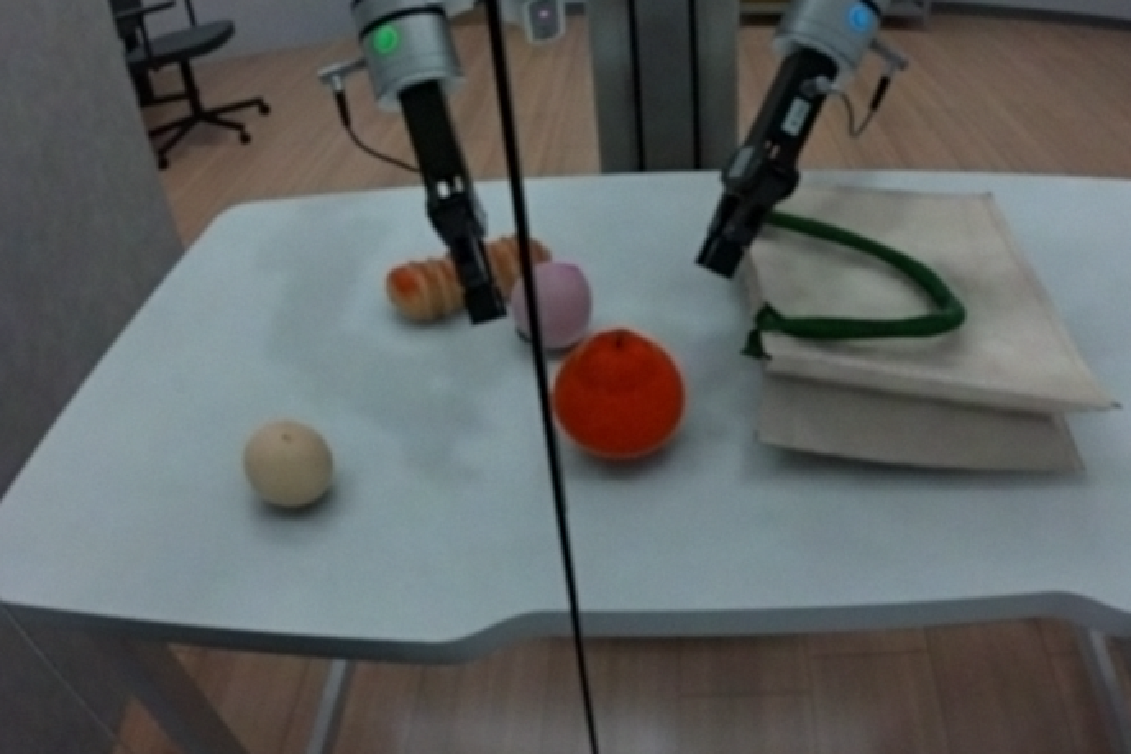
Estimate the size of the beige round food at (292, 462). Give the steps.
Physical size ≈ 6.0 cm
Opposite edges: (242, 462), (333, 462)
Size in the image = 333 - 242 = 91 px
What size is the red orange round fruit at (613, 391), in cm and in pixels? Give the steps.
Physical size ≈ 8.3 cm
Opposite edges: (561, 366), (679, 424)
Size in the image = √((679 - 561)² + (424 - 366)²) = 131 px
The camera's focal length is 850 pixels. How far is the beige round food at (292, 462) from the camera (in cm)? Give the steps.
Depth = focal length × physical size / size in the image = 850 × 6.0 / 91 = 56.0 cm
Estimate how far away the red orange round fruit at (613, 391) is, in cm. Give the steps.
Depth = focal length × physical size / size in the image = 850 × 8.3 / 131 = 53.9 cm
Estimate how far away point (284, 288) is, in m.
0.781
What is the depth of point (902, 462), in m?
0.518
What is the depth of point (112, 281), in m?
1.351
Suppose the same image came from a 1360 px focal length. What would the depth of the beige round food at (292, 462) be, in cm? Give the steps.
Depth = focal length × physical size / size in the image = 1360 × 6.0 / 91 = 89.7 cm
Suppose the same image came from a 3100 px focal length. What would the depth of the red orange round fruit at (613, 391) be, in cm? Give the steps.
Depth = focal length × physical size / size in the image = 3100 × 8.3 / 131 = 196.4 cm
